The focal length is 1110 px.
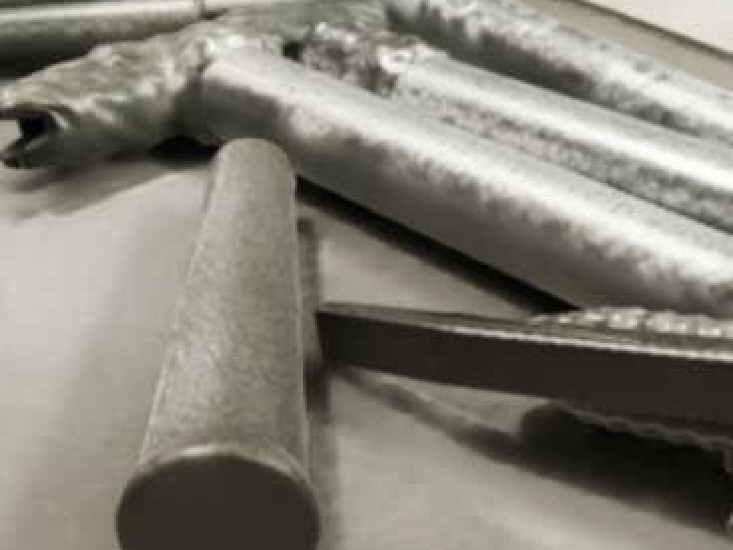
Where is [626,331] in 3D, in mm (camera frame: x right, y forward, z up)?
(41, 170, -9)

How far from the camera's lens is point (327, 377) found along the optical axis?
0.703 ft

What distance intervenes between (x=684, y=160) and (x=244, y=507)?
0.406 ft

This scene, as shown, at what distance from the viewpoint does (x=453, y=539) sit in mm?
172

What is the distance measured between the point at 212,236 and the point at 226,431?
7.1cm

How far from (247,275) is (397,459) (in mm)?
43

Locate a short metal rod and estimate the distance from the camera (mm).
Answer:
[230, 369], 172 mm

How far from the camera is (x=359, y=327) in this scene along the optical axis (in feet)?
0.666

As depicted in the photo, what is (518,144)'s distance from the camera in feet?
0.843

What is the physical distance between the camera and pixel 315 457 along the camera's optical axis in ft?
0.633

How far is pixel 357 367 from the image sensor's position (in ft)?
0.686

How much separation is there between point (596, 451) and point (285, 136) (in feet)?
0.411

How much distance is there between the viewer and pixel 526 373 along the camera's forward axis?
0.179 metres

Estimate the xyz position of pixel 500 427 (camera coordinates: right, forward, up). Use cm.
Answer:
(2.4, 19.6, -2.7)

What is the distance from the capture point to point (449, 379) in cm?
19.0
